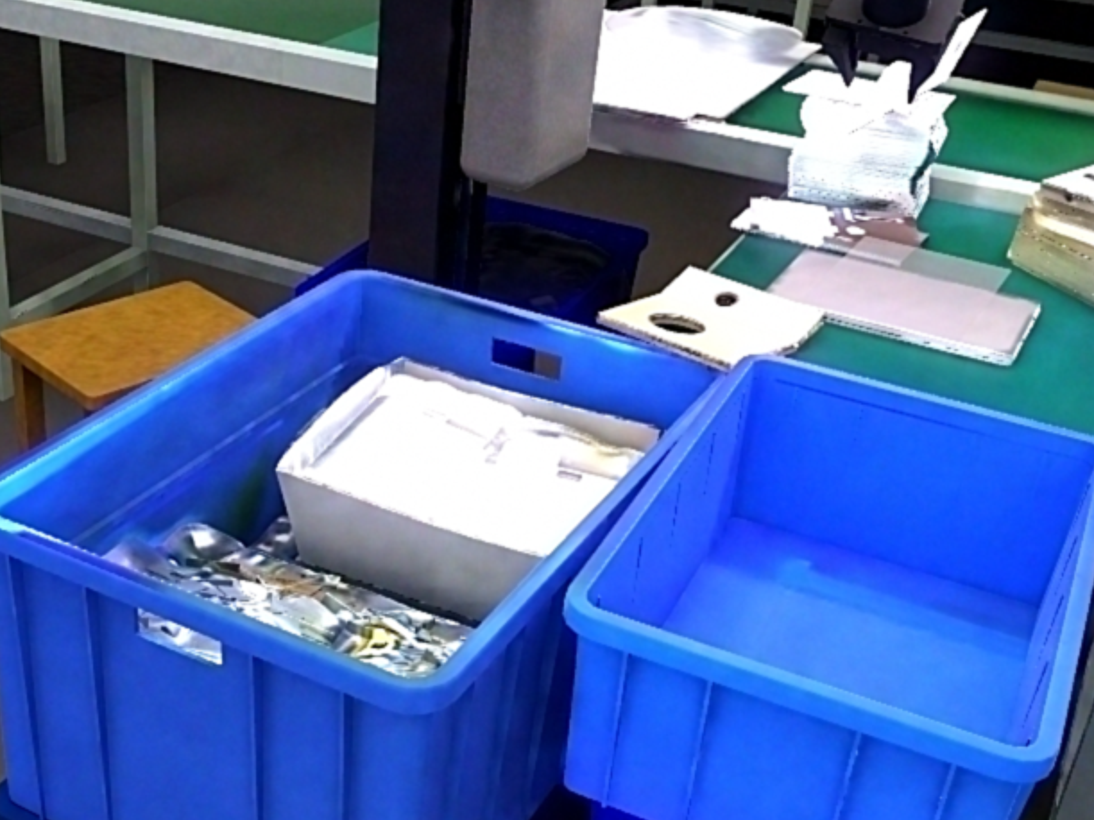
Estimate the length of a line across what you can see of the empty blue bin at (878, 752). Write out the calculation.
Real size ≈ 33.2 cm
Opposite edges: (579, 572), (1070, 698)
Apparent size = √((1070 − 579)² + (698 − 572)²) = 507 px
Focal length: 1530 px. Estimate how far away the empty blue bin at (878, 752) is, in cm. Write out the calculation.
Distance = focal length × real size / apparent size = 1530 × 33.2 / 507 = 100.2 cm
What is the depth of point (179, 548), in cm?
143.8
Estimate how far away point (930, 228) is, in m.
1.854
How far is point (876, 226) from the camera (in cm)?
182.1
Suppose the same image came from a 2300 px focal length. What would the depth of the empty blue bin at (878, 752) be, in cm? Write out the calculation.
Distance = focal length × real size / apparent size = 2300 × 33.2 / 507 = 150.6 cm
